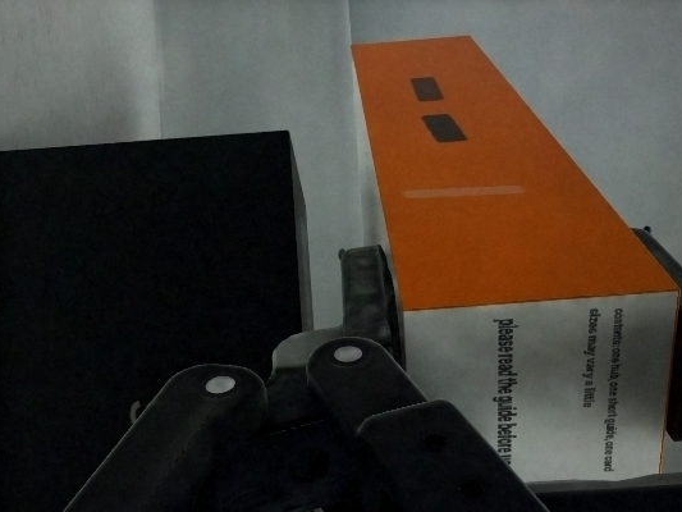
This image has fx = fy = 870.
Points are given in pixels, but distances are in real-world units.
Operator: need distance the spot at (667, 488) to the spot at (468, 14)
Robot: Approximately 401 mm.
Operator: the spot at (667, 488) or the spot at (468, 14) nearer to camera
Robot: The spot at (667, 488).
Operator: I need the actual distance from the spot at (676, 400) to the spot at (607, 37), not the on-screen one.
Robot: Approximately 365 mm.
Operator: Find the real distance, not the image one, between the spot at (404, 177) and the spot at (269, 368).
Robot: Approximately 57 mm.
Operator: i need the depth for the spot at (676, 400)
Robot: Approximately 141 mm.
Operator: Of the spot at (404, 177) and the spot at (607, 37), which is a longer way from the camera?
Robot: The spot at (607, 37).
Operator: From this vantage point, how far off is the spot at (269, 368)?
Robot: Approximately 204 mm.
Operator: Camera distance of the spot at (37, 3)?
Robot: Approximately 262 mm.
